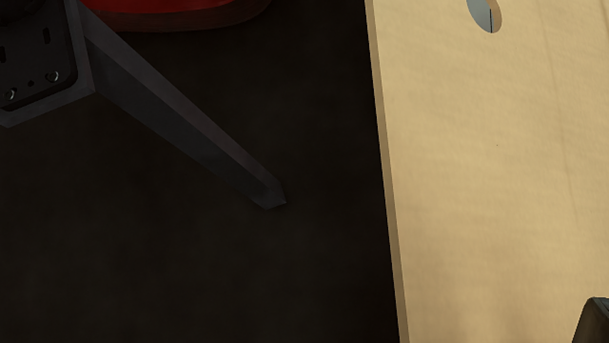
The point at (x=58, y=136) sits 54.8 in from the camera.
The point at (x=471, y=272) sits 5.3 in from the camera.
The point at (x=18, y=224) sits 53.5 in from the camera.
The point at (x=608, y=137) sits 7.2 in from the camera.
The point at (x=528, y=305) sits 5.6 in from the camera.
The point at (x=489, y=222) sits 5.6 in from the camera.
